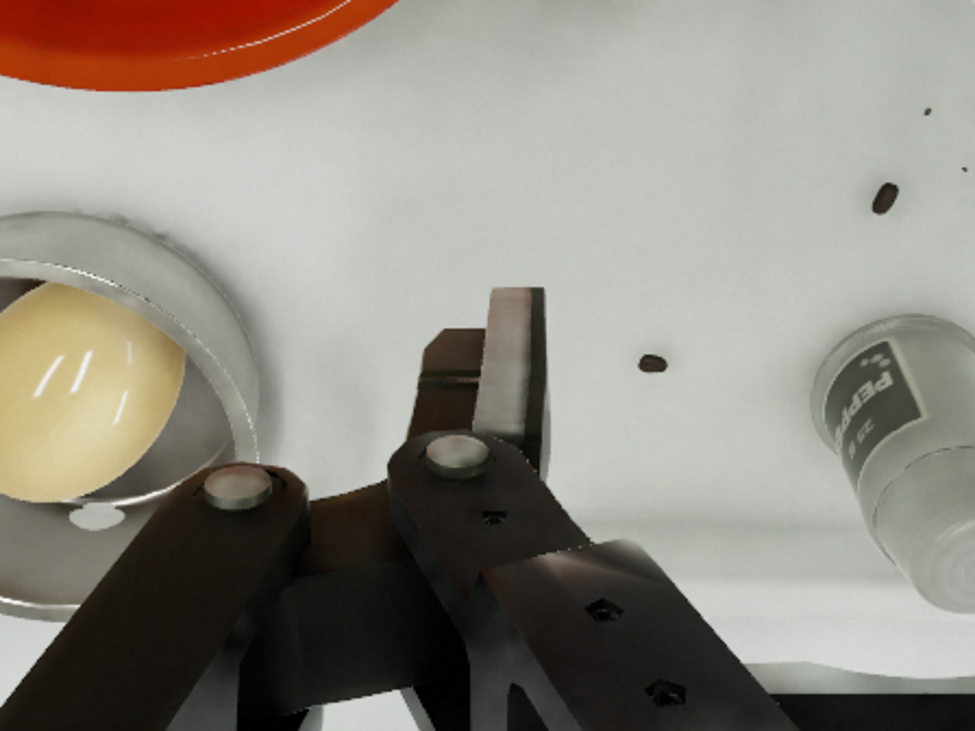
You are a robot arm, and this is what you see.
how much to nudge the hand left or right for the grey container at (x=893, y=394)
Answer in millimeters. Leave out the unit. Use signs: + is right. +54
Do I correct left or right to get aligned with the spot at (x=447, y=68)? left
The spot at (x=94, y=22) closer than 300 mm to the fingertips? Return a boolean. True
I need to know whether the spot at (x=33, y=51) is less than 260 mm from the hand's fingertips. Return a boolean. True
From the camera, how far is the grey container in millimeters? Leave out the unit. 327
